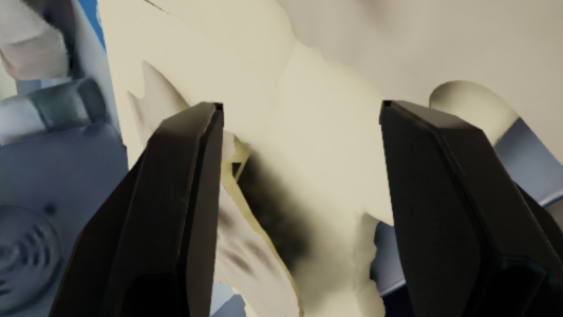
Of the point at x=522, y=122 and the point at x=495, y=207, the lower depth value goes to the point at x=495, y=207.
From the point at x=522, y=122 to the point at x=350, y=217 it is 0.089 metres.
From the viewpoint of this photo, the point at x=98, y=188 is 0.552 metres away.
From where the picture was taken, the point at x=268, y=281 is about 0.261 metres away.
